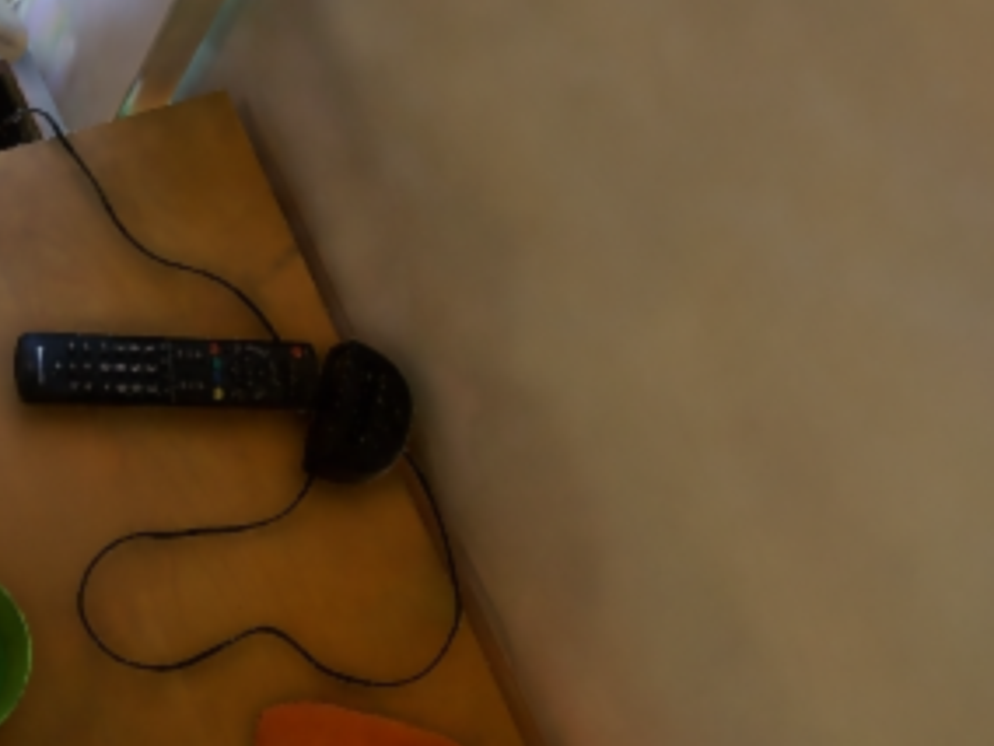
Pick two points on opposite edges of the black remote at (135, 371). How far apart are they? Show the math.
True size: about 21.3 cm
Edge pixels: (14, 369), (317, 375)
Apparent size = sqrt((317 - 14)^2 + (375 - 369)^2) = 303 px
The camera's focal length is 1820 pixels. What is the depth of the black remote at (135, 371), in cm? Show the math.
Depth = focal length * true size / apparent size = 1820 * 21.3 / 303 = 127.9 cm
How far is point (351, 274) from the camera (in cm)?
133.1
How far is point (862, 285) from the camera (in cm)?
88.2
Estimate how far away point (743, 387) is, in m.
0.990
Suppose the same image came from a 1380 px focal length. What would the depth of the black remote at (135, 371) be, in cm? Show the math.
Depth = focal length * true size / apparent size = 1380 * 21.3 / 303 = 97.0 cm
